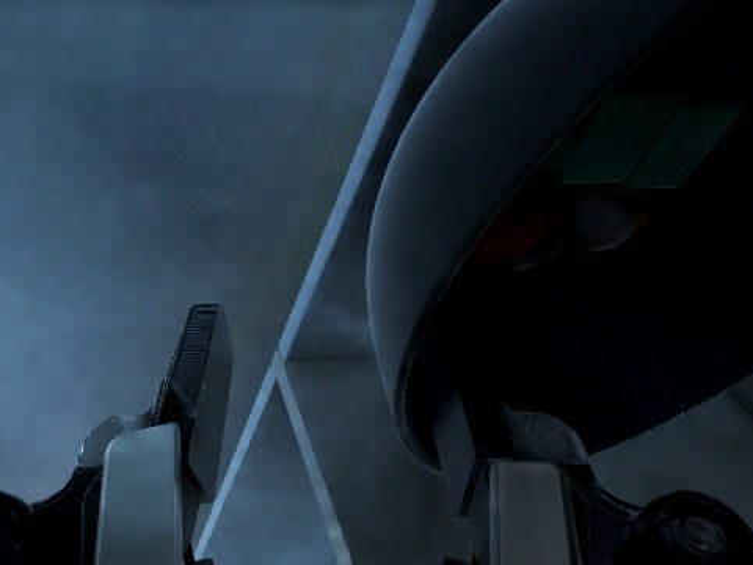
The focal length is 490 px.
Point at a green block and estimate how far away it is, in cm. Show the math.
Pixel: (665, 165)
Endpoints: (668, 188), (688, 80)
Size in pixels = √((688 − 668)² + (188 − 80)²) = 110 px
Real size ≈ 3.0 cm
Depth = focal length × real size ÷ size in pixels = 490 × 3.0 ÷ 110 = 13.4 cm
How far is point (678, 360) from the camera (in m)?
0.181
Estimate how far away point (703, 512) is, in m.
0.067
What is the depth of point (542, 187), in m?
0.147
